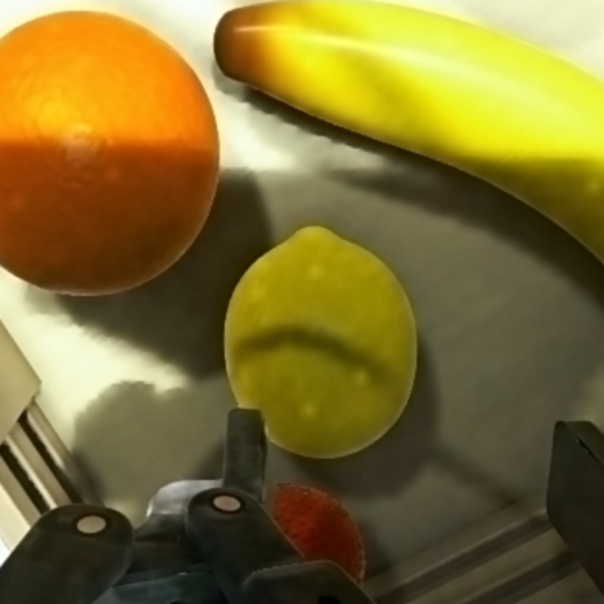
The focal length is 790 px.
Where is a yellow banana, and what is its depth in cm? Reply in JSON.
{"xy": [535, 112], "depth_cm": 19.7}
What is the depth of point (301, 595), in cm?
8.8
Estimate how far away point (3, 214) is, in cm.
17.7
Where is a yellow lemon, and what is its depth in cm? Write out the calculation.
Position in the image: (356, 329)
Edges: (249, 266), (393, 424)
Apparent span = √((393 − 249)² + (424 − 266)²) = 214 px
Actual span ≈ 5.5 cm
Depth = focal length × actual span ÷ apparent span = 790 × 5.5 ÷ 214 = 20.3 cm
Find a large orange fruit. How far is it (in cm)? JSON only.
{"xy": [37, 137], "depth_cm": 17.0}
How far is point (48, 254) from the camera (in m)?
0.181
